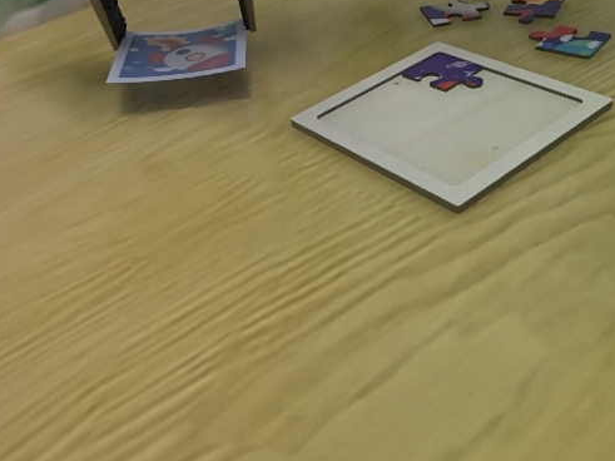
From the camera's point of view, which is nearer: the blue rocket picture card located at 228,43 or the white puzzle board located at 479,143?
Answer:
white puzzle board
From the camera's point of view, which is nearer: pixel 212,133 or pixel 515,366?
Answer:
pixel 515,366
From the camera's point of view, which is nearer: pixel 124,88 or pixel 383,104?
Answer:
pixel 383,104
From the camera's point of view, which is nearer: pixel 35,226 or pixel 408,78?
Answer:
pixel 35,226
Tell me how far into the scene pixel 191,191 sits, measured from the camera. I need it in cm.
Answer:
32
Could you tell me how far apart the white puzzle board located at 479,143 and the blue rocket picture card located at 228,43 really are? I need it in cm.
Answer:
16
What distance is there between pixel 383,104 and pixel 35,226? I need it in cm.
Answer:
18
